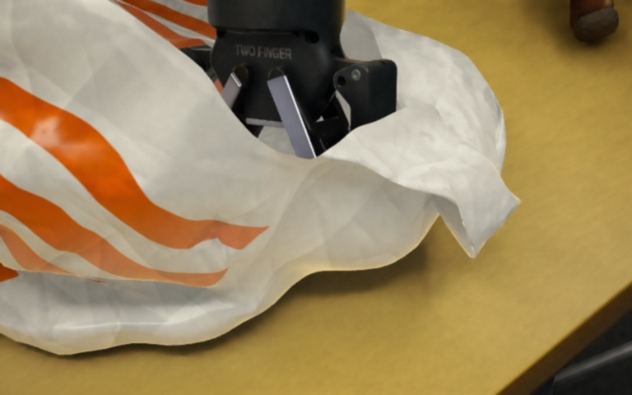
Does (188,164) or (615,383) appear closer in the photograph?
(188,164)

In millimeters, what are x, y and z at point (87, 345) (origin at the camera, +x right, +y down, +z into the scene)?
(-123, 80, 901)

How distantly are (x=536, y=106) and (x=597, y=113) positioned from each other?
0.038 metres

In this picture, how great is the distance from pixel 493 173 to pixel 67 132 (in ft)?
0.759

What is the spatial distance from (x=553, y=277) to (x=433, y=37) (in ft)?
0.716

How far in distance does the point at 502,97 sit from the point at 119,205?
0.347m

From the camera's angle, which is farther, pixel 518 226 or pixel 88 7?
pixel 518 226

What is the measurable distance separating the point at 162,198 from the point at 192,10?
26.6 cm

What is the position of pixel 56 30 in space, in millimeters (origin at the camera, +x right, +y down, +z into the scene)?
(-120, -77, 770)

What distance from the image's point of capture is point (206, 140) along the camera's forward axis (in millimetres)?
792

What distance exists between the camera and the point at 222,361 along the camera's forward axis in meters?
0.919

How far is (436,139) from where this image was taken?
87.6 cm

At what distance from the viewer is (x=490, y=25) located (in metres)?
1.110

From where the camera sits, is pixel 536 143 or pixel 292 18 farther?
pixel 536 143

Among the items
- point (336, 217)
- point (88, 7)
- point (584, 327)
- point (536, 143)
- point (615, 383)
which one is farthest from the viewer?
point (615, 383)

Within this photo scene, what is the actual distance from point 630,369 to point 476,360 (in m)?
1.274

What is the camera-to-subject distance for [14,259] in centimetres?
84.1

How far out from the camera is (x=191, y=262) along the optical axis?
0.844 meters

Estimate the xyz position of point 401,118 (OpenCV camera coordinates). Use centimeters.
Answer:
(4.5, -4.1, 86.8)

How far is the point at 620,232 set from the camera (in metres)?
0.980

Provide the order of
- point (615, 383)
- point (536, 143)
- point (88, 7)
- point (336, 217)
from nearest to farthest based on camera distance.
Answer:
1. point (88, 7)
2. point (336, 217)
3. point (536, 143)
4. point (615, 383)

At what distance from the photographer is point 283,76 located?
0.885 metres

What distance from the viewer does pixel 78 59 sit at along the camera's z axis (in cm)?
77.5
